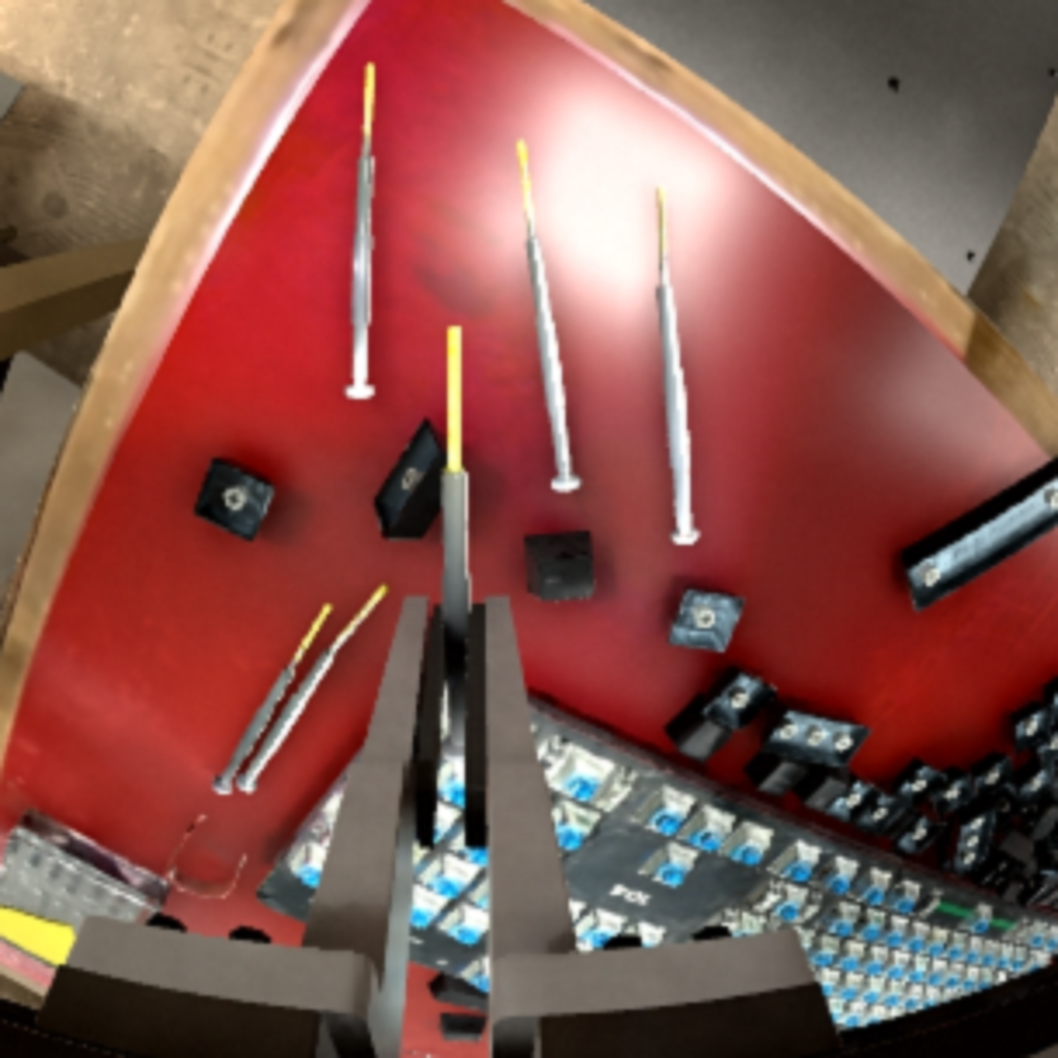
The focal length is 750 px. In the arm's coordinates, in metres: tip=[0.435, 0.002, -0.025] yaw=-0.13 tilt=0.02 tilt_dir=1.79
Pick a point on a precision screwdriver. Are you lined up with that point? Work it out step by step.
Precision screwdriver: pixel (327, 657)
Going straight down, the gripper lands at: (465, 487)
Error right in the image ~ -0.040 m
Error up in the image ~ -0.052 m
Image right, in the arm's axes = (cos(yaw), sin(yaw)) = (cos(-0.13), sin(-0.13)) = (0.992, -0.130)
Image up, in the arm's axes = (-sin(yaw), cos(yaw)) = (0.130, 0.992)
Move = error right * image right + error up * image up = -0.040 * (0.992, -0.130) + (-0.052) * (0.130, 0.992) = (-0.046, -0.046) m
Goal = tip + move = (0.435, 0.002) + (-0.046, -0.046) = (0.389, -0.044) m
Length of the move = sqrt((-0.046)**2 + (-0.046)**2) = 0.065 m
Lined up (within 0.02 m)? 0.065 >= 0.02, so no
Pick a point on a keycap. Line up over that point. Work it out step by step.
Keycap: pixel (553, 560)
Going straight down, the gripper lands at: (465, 487)
Error right in the image ~ 0.023 m
Error up in the image ~ -0.016 m
Image right, in the arm's axes = (cos(yaw), sin(yaw)) = (cos(-0.13), sin(-0.13)) = (0.992, -0.130)
Image up, in the arm's axes = (-sin(yaw), cos(yaw)) = (0.130, 0.992)
Move = error right * image right + error up * image up = 0.023 * (0.992, -0.130) + (-0.016) * (0.130, 0.992) = (0.021, -0.019) m
Goal = tip + move = (0.435, 0.002) + (0.021, -0.019) = (0.456, -0.017) m
Length of the move = sqrt(0.021**2 + (-0.019)**2) = 0.028 m
Lined up already (within 0.02 m)? 0.028 >= 0.02, so no
